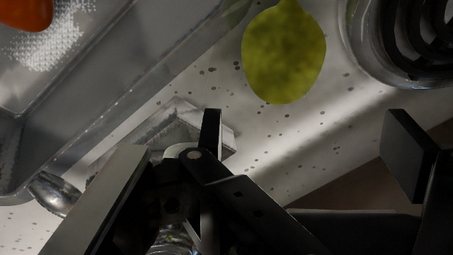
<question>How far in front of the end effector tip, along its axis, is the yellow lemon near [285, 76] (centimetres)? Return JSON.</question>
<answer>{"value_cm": 0.7}</answer>
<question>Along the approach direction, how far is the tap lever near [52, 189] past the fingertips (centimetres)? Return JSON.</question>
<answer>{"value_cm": 3.0}</answer>
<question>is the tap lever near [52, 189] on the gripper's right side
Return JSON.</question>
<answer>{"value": false}</answer>
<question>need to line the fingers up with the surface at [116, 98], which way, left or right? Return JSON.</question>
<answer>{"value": "left"}</answer>
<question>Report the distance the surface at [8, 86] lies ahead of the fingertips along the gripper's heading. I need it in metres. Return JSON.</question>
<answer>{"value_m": 0.113}</answer>
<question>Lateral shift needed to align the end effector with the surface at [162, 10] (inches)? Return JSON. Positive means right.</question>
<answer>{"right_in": -2.8}</answer>
